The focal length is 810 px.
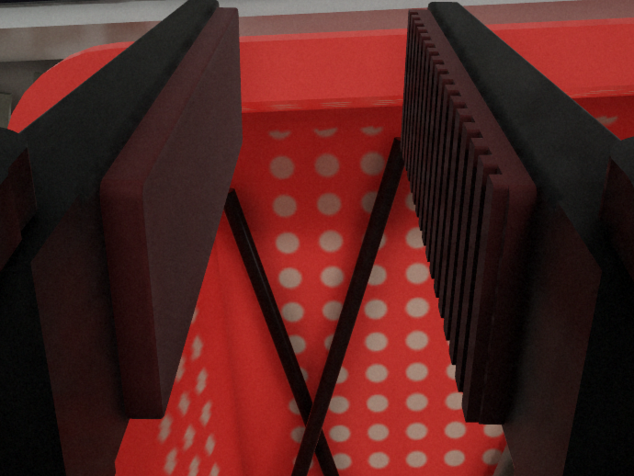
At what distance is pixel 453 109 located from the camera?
0.08 m

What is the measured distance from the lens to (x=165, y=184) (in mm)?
66

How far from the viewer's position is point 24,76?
0.23m

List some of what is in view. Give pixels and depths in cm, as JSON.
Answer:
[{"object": "black chopstick", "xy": [282, 344], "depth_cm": 26.1}]

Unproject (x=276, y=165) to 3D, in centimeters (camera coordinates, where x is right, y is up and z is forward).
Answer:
(-1.2, 2.1, 24.0)

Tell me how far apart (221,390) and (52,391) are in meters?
0.22

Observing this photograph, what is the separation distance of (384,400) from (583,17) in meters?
0.14

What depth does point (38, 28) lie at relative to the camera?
19.1cm

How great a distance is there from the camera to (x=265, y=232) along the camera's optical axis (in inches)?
9.83

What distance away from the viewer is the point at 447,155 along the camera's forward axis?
0.08 m

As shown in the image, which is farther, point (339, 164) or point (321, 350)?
point (321, 350)

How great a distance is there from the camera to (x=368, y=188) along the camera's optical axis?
24.3cm

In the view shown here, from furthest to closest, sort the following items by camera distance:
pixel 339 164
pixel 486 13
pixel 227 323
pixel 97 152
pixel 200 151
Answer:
pixel 227 323 → pixel 339 164 → pixel 486 13 → pixel 200 151 → pixel 97 152

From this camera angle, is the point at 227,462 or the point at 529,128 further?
the point at 227,462

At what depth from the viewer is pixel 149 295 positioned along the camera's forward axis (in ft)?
0.20

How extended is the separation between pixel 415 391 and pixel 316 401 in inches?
1.38

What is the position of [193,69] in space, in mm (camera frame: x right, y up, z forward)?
(-13, 18, 86)
